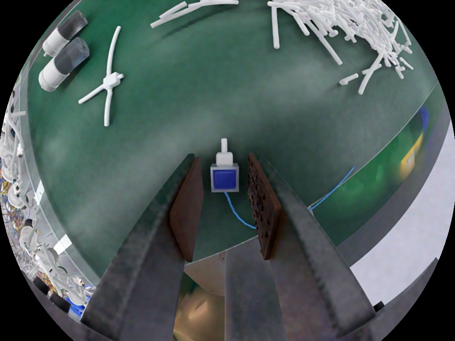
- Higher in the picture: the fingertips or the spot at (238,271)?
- The fingertips are higher in the picture.
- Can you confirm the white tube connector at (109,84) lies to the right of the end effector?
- nope
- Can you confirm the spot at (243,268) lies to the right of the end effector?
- yep
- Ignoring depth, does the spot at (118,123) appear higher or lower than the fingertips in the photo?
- In the photo, the spot at (118,123) appears higher than the fingertips.
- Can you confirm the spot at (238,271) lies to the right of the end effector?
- yep
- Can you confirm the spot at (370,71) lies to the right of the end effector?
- yep
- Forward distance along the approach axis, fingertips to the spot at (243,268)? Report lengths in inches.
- Estimated 6.0 inches.
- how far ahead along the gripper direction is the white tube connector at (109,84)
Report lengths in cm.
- Looks like 1.8 centimetres.
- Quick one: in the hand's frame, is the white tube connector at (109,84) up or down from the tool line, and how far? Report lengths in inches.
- Go 2.5 inches up.
